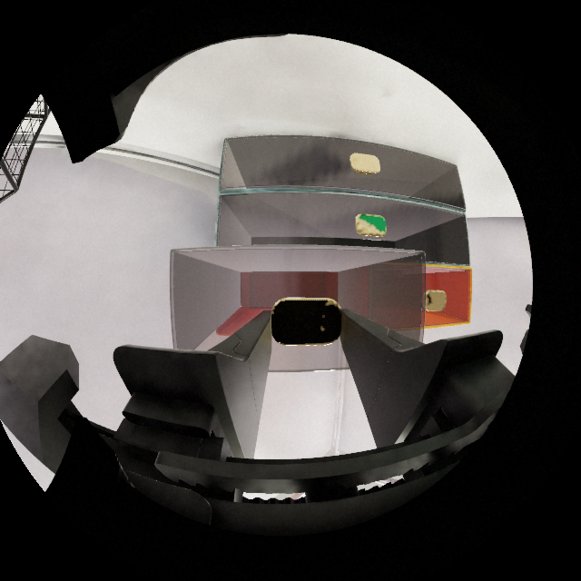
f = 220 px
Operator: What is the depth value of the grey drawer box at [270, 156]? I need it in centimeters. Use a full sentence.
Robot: The grey drawer box at [270, 156] has a depth from the camera of 21.3 cm.
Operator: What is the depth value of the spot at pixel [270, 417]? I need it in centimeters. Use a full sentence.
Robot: The spot at pixel [270, 417] has a depth from the camera of 51.6 cm.
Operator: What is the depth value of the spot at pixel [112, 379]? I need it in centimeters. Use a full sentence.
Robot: The spot at pixel [112, 379] has a depth from the camera of 24.4 cm.
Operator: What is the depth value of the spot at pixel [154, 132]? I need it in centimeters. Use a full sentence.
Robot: The spot at pixel [154, 132] has a depth from the camera of 17.4 cm.
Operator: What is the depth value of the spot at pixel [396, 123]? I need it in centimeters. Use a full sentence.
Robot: The spot at pixel [396, 123] has a depth from the camera of 17.5 cm.
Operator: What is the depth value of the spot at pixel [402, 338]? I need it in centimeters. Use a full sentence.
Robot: The spot at pixel [402, 338] has a depth from the camera of 7.1 cm.
